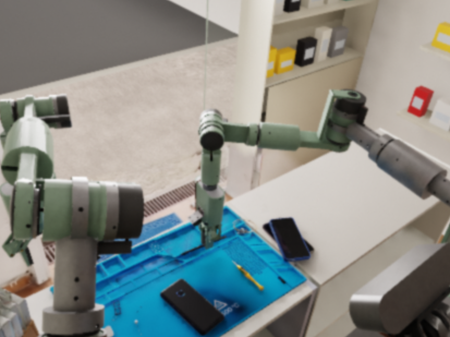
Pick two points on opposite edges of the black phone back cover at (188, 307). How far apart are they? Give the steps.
Real span ≈ 6.8 cm
Endpoints: (182, 315), (200, 295)
Apparent span = √((200 - 182)² + (315 - 295)²) = 27 px
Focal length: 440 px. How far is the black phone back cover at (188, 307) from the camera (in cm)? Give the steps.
Depth = focal length · real span / apparent span = 440 · 6.8 / 27 = 110.8 cm
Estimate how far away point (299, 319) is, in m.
1.26
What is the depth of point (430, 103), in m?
2.62
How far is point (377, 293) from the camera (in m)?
0.45
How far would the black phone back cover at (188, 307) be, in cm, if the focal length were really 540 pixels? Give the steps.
Depth = focal length · real span / apparent span = 540 · 6.8 / 27 = 136.0 cm
